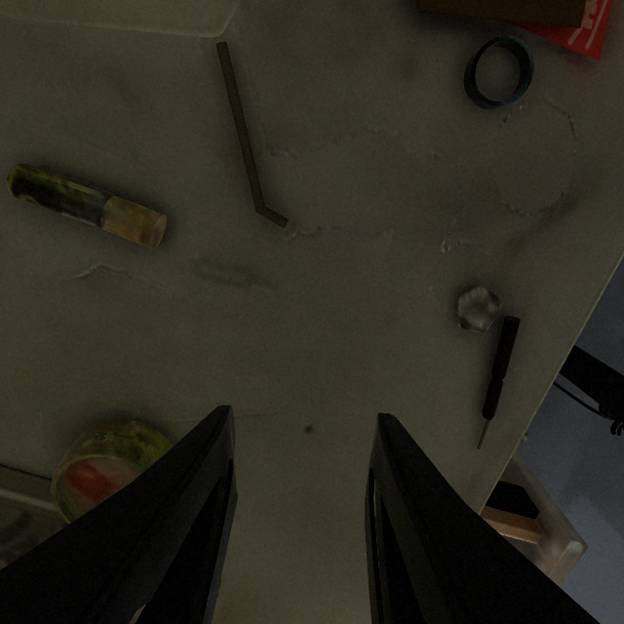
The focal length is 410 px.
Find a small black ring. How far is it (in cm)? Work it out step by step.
Position in the image: (525, 57)
Opposite edges: (477, 50), (521, 95)
Apparent size = √((521 − 477)² + (95 − 50)²) = 63 px
Real size ≈ 2.2 cm
Depth = focal length × real size ÷ apparent size = 410 × 2.2 ÷ 63 = 14.3 cm
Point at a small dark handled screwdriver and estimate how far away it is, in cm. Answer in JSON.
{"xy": [491, 404], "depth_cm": 18.1}
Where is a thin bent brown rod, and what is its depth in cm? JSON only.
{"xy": [246, 142], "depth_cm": 15.0}
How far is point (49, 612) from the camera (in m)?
0.04
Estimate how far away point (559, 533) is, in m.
0.38
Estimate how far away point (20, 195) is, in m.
0.15
